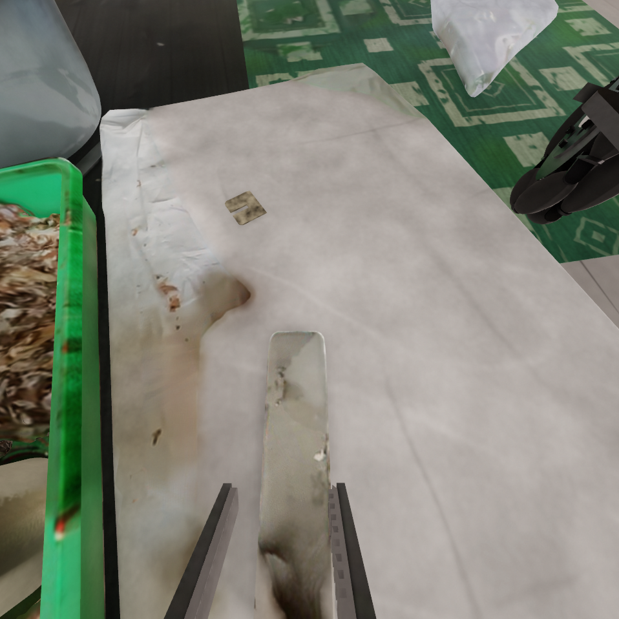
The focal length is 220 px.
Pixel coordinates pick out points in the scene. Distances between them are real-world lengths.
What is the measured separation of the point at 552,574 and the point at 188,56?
0.813m

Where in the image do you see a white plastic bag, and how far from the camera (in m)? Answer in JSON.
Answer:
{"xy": [482, 17], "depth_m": 0.389}

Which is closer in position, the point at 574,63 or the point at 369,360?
the point at 369,360

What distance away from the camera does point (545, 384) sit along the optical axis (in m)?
0.214

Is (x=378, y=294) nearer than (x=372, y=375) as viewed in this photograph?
No

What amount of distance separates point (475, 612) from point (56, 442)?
0.309 m

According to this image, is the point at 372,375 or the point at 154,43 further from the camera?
the point at 154,43

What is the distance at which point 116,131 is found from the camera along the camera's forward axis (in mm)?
323

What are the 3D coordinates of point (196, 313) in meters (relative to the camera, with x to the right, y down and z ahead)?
(-0.120, 0.004, 0.232)

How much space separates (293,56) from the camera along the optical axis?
41.2 cm

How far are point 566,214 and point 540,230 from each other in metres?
0.097

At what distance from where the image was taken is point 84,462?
163 millimetres

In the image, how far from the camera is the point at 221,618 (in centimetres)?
15.3

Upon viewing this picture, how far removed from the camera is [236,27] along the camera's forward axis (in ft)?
1.471

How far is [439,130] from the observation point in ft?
1.131

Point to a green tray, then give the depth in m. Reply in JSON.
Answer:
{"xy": [68, 482], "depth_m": 0.134}

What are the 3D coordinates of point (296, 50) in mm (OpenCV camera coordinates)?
(-25, -485, 420)

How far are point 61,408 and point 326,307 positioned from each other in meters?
0.217

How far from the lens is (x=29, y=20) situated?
222 millimetres
